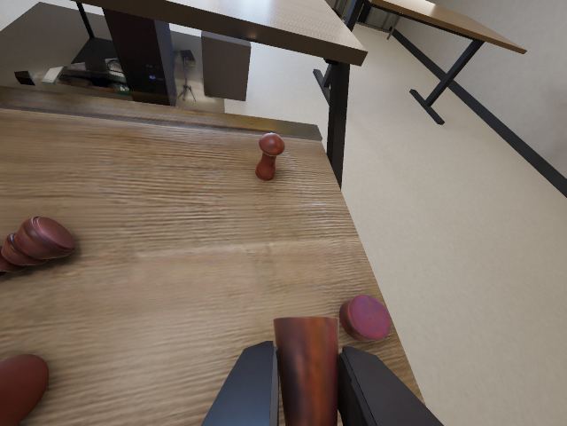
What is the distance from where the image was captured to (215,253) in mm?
200

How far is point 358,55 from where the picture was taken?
0.236m

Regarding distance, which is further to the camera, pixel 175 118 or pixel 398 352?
pixel 175 118

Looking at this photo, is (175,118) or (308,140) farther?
(308,140)

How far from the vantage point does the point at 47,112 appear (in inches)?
9.46

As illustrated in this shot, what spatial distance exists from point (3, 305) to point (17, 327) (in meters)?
0.019

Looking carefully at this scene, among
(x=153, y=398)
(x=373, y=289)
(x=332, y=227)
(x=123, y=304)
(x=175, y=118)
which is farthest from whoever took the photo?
(x=175, y=118)

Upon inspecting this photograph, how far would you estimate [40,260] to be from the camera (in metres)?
0.153

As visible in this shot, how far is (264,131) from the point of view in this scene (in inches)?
12.21

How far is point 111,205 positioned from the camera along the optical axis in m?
0.200

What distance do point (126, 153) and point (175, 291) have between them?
0.169 metres

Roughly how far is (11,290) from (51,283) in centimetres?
2.2

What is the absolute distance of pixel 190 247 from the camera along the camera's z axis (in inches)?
7.76

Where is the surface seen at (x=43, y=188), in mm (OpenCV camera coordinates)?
(-218, -22, 194)

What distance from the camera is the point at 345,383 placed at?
6.6 cm

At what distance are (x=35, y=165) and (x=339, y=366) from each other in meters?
0.303

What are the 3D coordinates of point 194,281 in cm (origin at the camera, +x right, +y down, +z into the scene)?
(-7.6, 5.8, 18.2)

